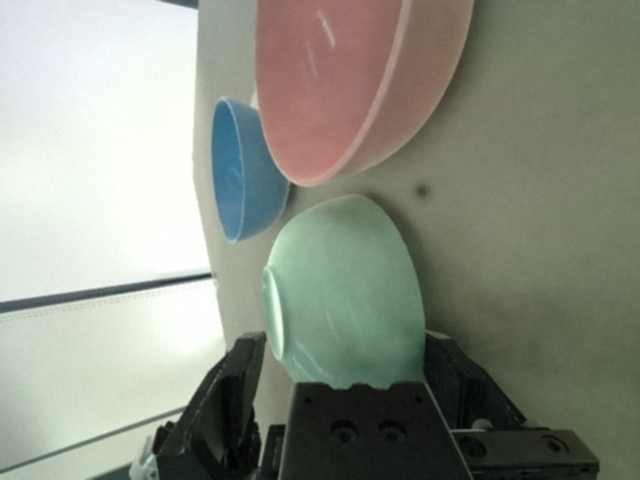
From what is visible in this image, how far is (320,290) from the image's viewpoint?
143mm

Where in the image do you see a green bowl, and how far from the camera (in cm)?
[349, 306], 13.8 cm

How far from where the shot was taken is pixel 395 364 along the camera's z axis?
5.52 inches

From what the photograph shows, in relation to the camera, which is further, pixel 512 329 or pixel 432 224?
pixel 432 224

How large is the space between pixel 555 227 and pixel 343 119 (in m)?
0.125

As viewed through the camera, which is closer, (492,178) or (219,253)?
(492,178)

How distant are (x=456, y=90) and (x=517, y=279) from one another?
0.083 metres

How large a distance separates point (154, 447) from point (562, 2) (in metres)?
0.412

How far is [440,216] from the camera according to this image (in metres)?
0.148

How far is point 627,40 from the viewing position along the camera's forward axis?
0.280 ft

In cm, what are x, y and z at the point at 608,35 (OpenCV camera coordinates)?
(8.3, -5.9, 8.9)

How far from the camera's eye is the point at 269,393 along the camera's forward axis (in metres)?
0.452

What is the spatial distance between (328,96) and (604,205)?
15.0cm

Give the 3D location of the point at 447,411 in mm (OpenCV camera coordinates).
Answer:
(49, 66, 119)

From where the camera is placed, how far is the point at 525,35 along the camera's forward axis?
0.352 feet

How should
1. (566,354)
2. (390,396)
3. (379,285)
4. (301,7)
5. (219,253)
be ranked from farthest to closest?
1. (219,253)
2. (301,7)
3. (379,285)
4. (566,354)
5. (390,396)

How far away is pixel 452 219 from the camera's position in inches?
5.59

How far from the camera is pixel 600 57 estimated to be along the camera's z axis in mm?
91
